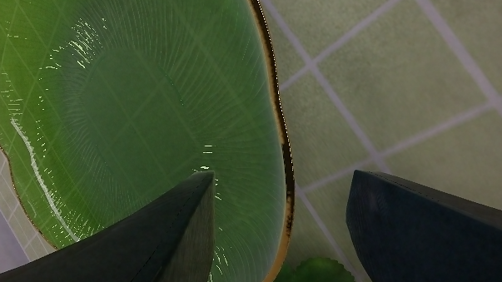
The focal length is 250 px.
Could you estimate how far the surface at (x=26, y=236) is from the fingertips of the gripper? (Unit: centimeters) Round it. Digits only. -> 42
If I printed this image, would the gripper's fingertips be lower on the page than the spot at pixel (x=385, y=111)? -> yes
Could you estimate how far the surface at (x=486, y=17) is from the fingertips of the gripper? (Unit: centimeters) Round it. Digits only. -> 9
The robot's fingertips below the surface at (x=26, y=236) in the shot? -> no
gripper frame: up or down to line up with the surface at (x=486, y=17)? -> up
